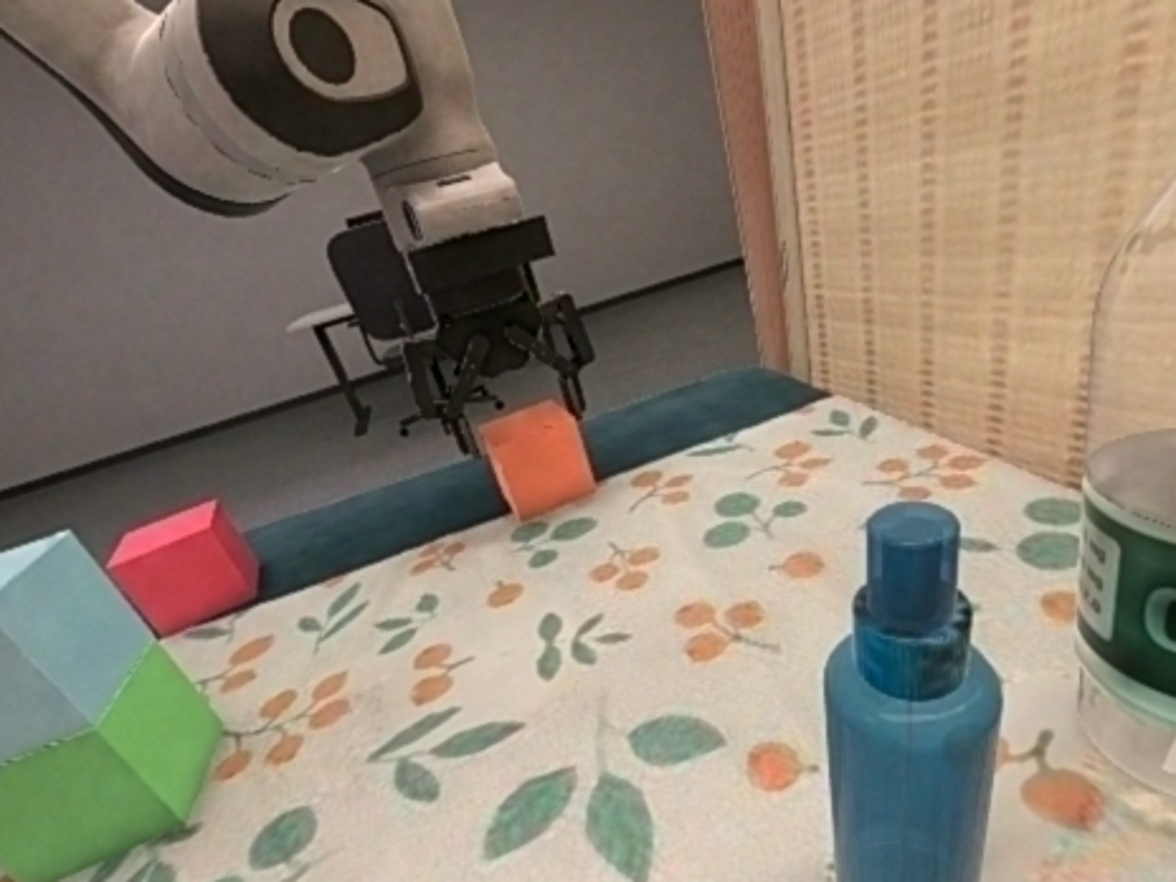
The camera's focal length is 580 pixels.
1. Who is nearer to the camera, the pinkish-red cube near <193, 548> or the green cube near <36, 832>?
The green cube
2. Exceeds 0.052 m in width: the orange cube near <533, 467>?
Yep
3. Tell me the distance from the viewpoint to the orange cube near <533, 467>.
0.472 m
